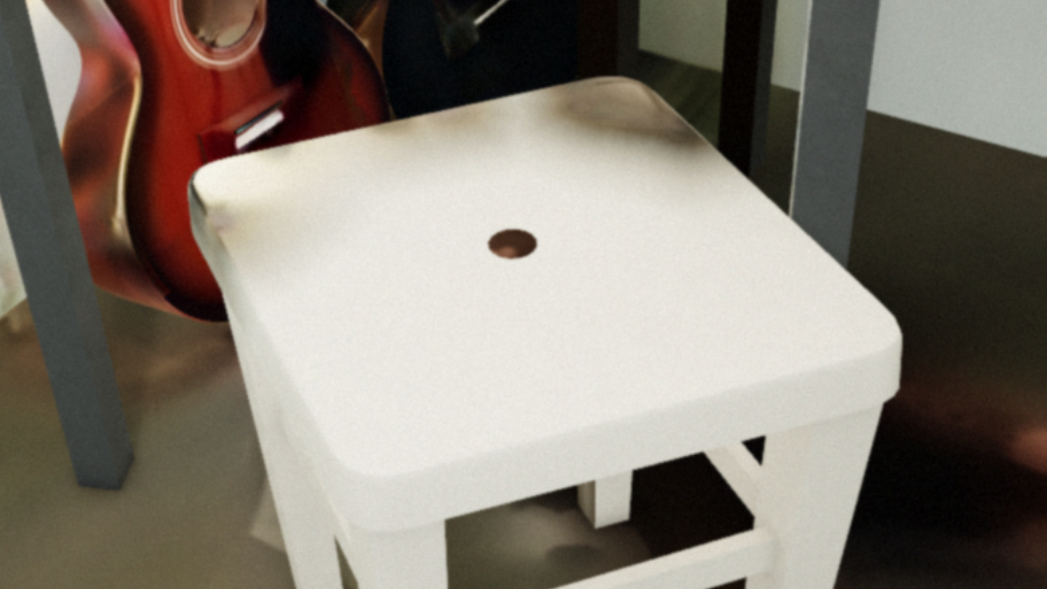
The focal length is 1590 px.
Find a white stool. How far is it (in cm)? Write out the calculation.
Position in the image: (693, 271)
Endpoints: (236, 346), (901, 346)
Span in the image = 901 − 236 = 665 px
Real span ≈ 40.2 cm
Distance = focal length × real span ÷ span in the image = 1590 × 40.2 ÷ 665 = 96.1 cm
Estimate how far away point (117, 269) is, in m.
1.512
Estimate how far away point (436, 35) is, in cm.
177.6
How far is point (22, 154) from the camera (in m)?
1.260
